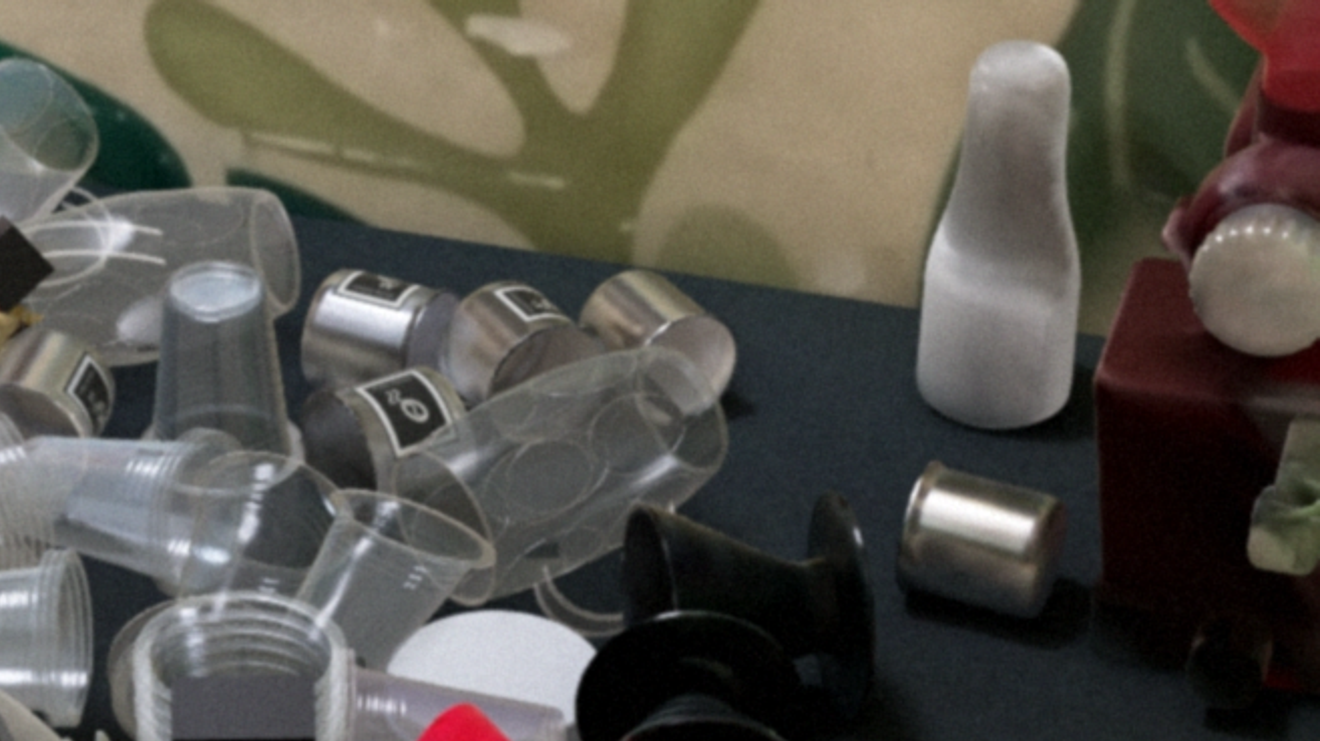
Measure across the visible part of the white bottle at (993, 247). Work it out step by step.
Actual size: about 6.1 cm
Opposite edges: (932, 242), (1078, 256)
Apparent size = sqrt((1078 - 932)^2 + (256 - 242)^2) = 147 px
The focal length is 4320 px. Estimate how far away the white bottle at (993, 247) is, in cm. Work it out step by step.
Depth = focal length * actual size / apparent size = 4320 * 6.1 / 147 = 179.3 cm
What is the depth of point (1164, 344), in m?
1.651
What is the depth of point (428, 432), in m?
1.737
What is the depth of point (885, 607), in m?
1.721
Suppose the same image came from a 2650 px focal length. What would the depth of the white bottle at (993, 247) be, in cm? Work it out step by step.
Depth = focal length * actual size / apparent size = 2650 * 6.1 / 147 = 110.0 cm
